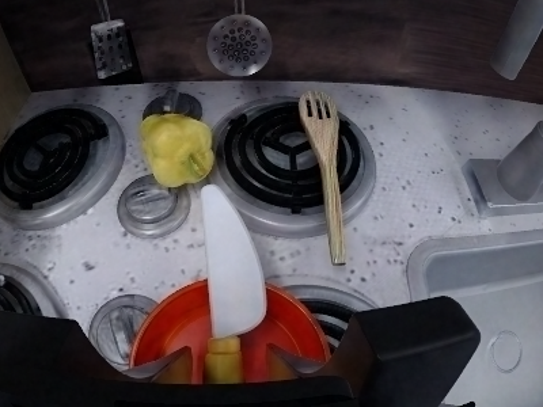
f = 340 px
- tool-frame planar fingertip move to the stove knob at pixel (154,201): Left: 49 mm, up: 28 mm.
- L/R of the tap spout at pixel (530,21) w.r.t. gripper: Right.
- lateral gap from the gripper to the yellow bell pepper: Left: 32 mm.
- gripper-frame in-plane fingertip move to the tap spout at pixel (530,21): Right: 152 mm, up: 160 mm.
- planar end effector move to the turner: Left: 94 mm, up: 145 mm.
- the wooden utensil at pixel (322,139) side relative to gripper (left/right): Right.
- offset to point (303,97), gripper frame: Right: 65 mm, up: 88 mm, forward: 174 mm.
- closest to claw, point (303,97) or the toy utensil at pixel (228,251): The toy utensil at pixel (228,251).
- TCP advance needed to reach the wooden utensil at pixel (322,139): 131 mm.
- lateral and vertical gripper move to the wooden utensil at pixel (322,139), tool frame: Right: 71 mm, up: 64 mm.
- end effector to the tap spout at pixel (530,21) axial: 26 mm.
